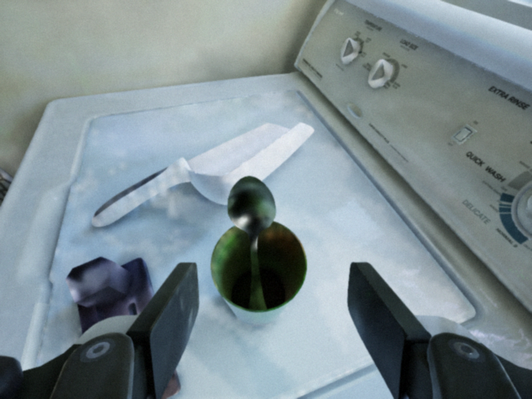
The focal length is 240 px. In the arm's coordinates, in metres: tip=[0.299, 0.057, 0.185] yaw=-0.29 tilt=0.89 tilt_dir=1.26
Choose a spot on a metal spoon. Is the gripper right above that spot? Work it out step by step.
Metal spoon: pixel (253, 206)
Where the gripper would land: (263, 339)
Error right in the image ≈ -0.011 m
Error up in the image ≈ 0.074 m
Image right, in the arm's axes = (cos(yaw), sin(yaw)) = (cos(-0.29), sin(-0.29)) = (0.958, -0.286)
Image up, in the arm's axes = (-sin(yaw), cos(yaw)) = (0.286, 0.958)
Move = error right · image right + error up · image up = -0.011 · (0.958, -0.286) + 0.074 · (0.286, 0.958) = (0.011, 0.074) m
New position = tip + move = (0.299, 0.057) + (0.011, 0.074) = (0.310, 0.131) m
Length of the move = √(0.011² + 0.074²) = 0.075 m
Lined up (within 0.02 m)? 0.075 ≥ 0.02, so no
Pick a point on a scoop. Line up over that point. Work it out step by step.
Scoop: pixel (280, 144)
Where the gripper would land: (263, 339)
Error right in the image ≈ 0.019 m
Error up in the image ≈ 0.212 m
Image right, in the arm's axes = (cos(yaw), sin(yaw)) = (cos(-0.29), sin(-0.29)) = (0.958, -0.286)
Image up, in the arm's axes = (-sin(yaw), cos(yaw)) = (0.286, 0.958)
Move = error right · image right + error up · image up = 0.019 · (0.958, -0.286) + 0.212 · (0.286, 0.958) = (0.079, 0.198) m
New position = tip + move = (0.299, 0.057) + (0.079, 0.198) = (0.378, 0.255) m
Length of the move = √(0.079² + 0.198²) = 0.213 m
Lined up before the move (within 0.02 m)? 0.213 ≥ 0.02, so no
